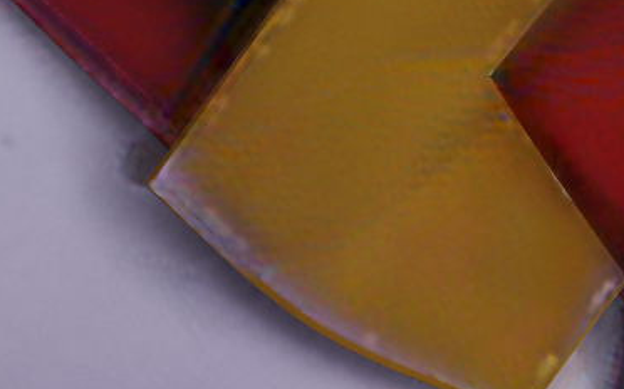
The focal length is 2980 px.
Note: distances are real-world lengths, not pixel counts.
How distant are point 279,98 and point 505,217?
74 millimetres

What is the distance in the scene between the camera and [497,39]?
31.77 inches

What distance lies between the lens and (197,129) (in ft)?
2.550

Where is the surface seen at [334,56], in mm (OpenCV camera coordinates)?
(6, -36, 788)

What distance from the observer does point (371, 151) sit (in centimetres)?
79.4

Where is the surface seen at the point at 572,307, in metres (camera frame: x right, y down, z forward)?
(0.071, 0.031, 0.817)

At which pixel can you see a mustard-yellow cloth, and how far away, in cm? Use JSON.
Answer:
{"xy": [376, 133], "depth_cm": 79.4}

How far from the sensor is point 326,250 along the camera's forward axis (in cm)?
79.0

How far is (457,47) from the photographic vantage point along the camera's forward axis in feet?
2.632

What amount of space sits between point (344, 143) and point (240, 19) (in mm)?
46

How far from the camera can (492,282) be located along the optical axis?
80.8 cm

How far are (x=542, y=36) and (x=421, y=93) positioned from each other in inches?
2.08

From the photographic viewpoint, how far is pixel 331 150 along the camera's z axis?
789 mm

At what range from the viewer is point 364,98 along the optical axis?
0.792m

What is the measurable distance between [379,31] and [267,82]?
35 millimetres
